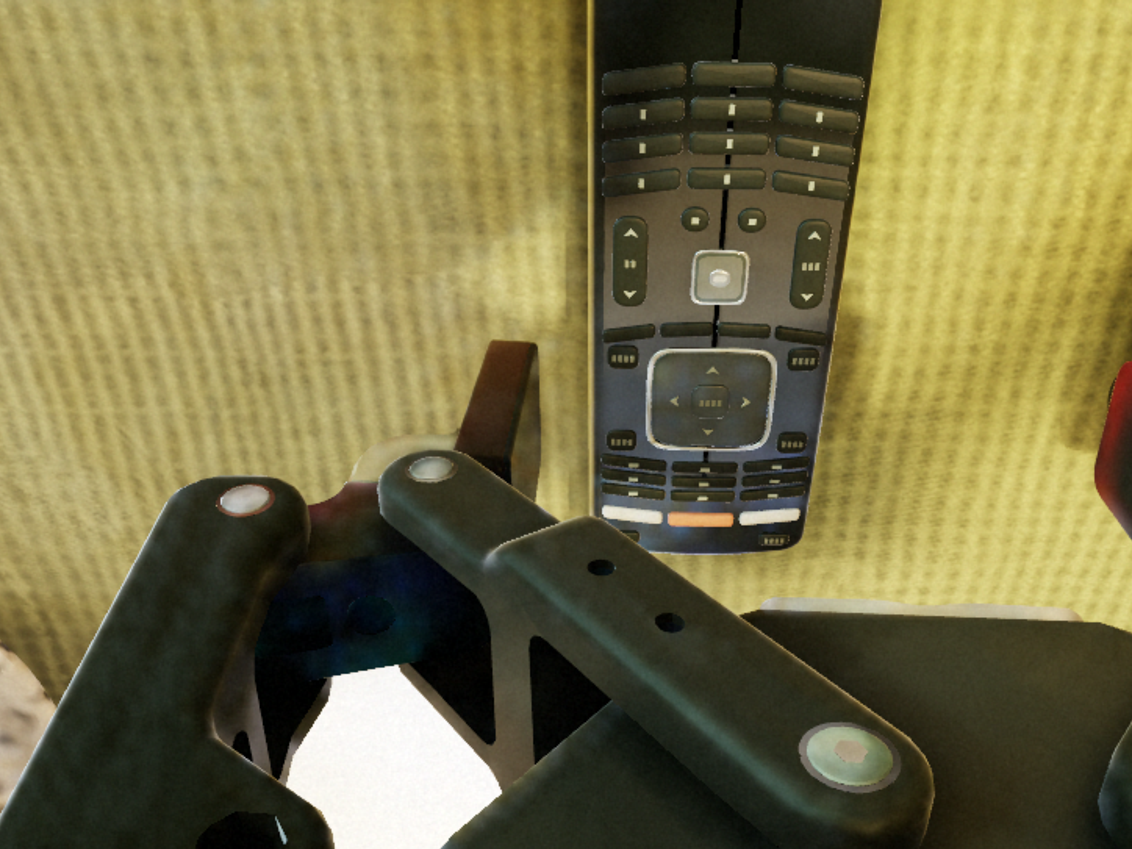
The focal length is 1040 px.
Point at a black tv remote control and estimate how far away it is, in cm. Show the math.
Location: (713, 288)
Endpoints: (587, 277), (843, 277)
Span in pixels = 843 − 587 = 256 px
Physical span ≈ 5.1 cm
Depth = focal length × physical span / span in pixels = 1040 × 5.1 / 256 = 20.7 cm
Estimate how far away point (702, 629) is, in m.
0.08
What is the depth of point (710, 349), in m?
0.22
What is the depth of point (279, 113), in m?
0.21
